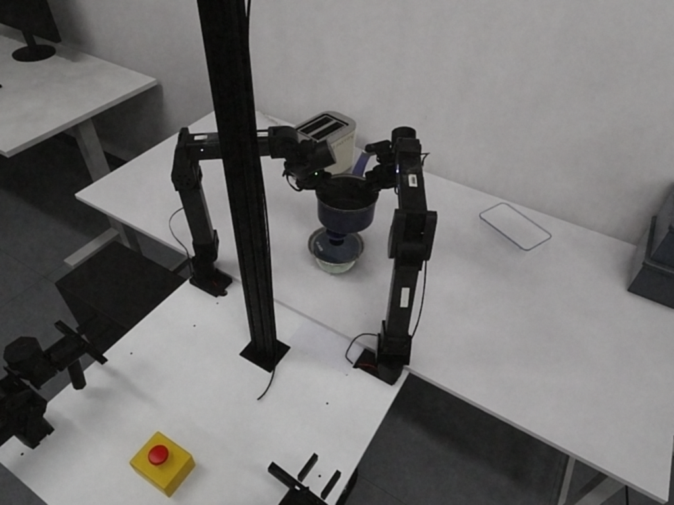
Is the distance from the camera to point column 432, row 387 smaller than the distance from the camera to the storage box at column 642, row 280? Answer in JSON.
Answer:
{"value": false}
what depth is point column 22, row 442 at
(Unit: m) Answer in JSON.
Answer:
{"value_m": 1.03}
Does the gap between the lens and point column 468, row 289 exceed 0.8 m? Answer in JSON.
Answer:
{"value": true}
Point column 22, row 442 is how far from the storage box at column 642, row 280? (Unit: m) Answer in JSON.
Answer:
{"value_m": 1.62}
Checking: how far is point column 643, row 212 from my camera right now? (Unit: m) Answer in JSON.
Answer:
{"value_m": 1.46}
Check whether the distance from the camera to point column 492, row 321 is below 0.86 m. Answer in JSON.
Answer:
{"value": false}
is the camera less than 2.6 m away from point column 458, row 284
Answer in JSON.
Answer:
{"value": true}
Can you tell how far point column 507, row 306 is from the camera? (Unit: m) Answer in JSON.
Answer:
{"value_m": 1.33}
